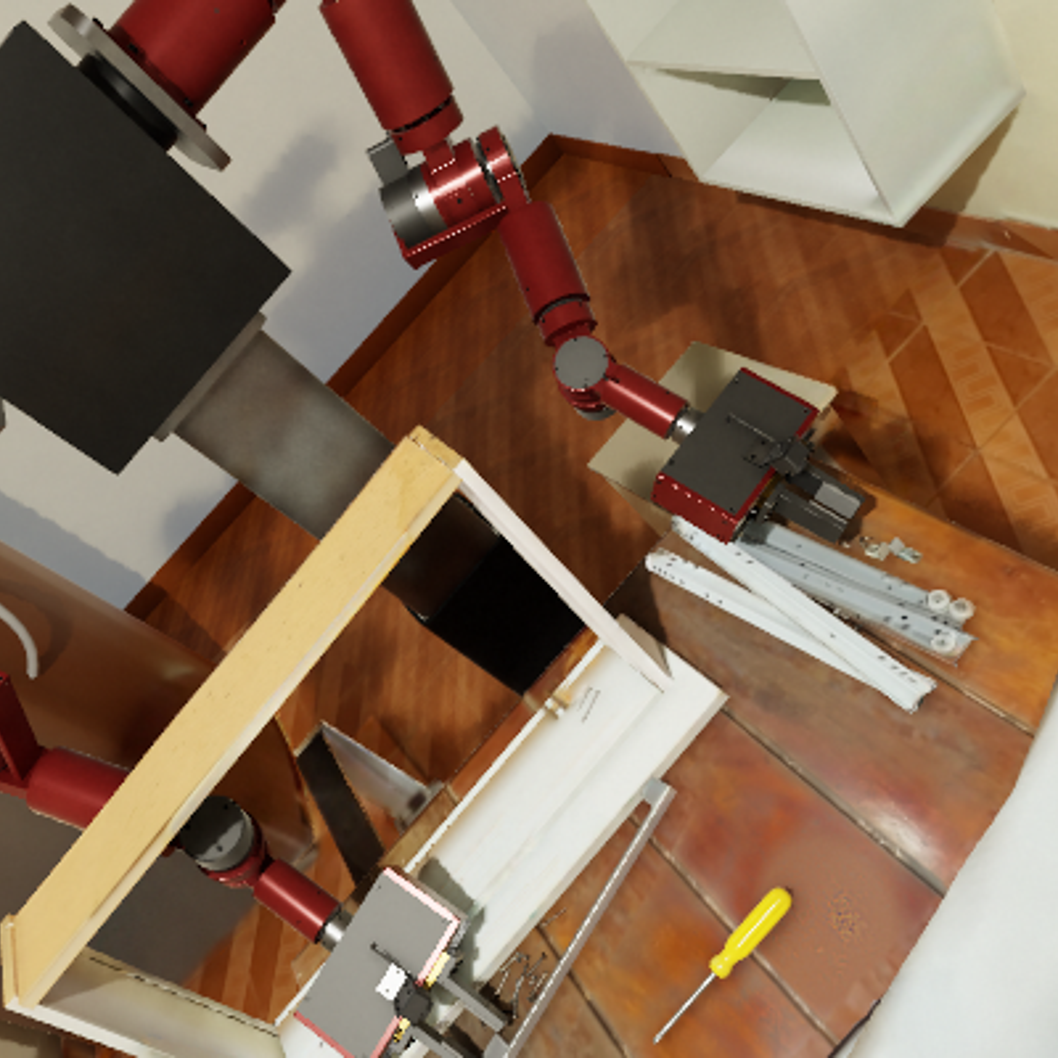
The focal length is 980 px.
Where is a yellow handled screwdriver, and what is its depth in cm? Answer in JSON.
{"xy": [723, 961], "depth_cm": 75.7}
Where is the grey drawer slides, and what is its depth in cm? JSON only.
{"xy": [890, 617], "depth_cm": 83.1}
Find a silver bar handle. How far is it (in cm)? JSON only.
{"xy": [657, 794], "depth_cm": 87.9}
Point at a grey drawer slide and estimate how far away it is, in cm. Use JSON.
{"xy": [937, 607], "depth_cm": 80.3}
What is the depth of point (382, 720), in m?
2.480
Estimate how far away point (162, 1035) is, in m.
0.850
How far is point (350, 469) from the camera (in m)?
1.149
